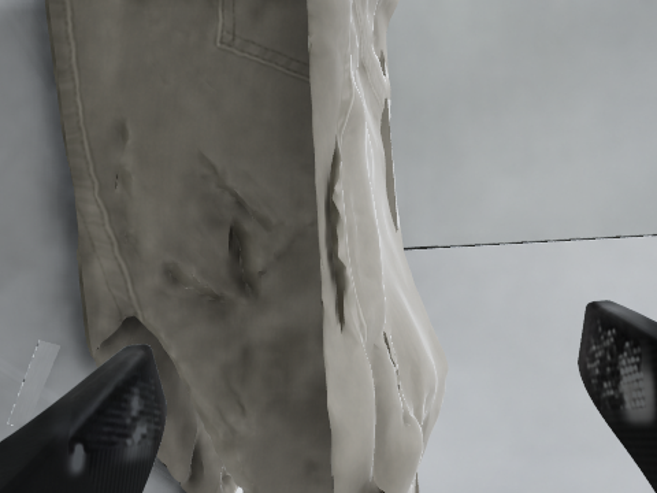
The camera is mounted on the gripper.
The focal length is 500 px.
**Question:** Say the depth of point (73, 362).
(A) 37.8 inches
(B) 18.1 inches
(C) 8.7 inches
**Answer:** (C)

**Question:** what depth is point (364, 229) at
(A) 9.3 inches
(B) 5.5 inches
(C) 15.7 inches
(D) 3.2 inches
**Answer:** (B)

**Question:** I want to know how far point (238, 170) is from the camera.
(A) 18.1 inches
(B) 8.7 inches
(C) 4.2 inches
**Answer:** (B)

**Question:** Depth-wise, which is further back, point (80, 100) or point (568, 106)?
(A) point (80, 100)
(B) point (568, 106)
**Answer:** (B)

